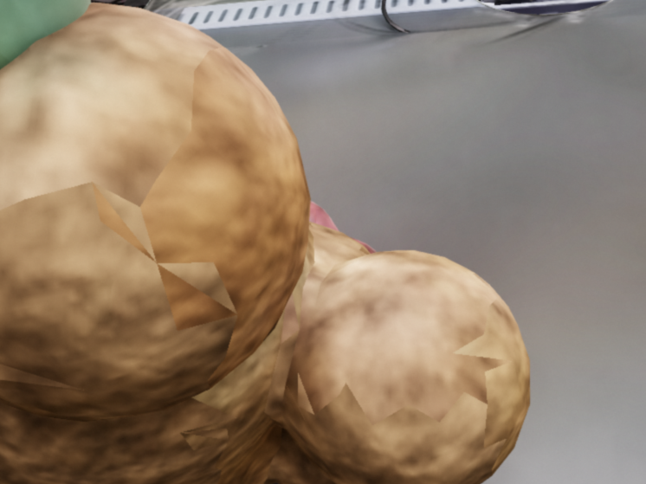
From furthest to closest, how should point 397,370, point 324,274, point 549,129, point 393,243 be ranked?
point 549,129 > point 393,243 > point 324,274 > point 397,370

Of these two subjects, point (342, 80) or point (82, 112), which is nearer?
point (82, 112)

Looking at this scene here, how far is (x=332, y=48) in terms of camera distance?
41.8 centimetres

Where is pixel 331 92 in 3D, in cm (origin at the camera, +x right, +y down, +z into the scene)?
(0.5, -8.4, 38.1)

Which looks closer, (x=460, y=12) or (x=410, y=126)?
(x=410, y=126)

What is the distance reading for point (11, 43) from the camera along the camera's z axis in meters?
0.088

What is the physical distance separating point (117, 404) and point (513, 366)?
0.271ft

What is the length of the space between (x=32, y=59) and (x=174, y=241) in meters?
0.031

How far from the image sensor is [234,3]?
1.612 feet

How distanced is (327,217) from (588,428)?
0.351 ft

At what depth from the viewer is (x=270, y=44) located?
435 mm

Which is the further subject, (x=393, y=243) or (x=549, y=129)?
(x=549, y=129)

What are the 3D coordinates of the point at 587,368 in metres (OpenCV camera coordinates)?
(0.089, 0.042, 0.228)

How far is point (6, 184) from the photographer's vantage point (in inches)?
3.31

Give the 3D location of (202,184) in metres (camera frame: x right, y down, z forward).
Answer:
(-0.016, -0.008, 0.091)

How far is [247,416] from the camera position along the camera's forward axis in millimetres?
148

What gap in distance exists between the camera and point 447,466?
139 mm

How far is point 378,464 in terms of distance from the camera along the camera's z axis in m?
0.139

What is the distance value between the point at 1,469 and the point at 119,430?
0.089 feet

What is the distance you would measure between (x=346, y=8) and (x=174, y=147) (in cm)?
39.7

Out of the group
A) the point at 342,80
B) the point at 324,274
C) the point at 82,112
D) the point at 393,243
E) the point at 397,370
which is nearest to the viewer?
the point at 82,112

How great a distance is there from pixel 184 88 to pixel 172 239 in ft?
0.070

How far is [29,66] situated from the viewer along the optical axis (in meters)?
0.089
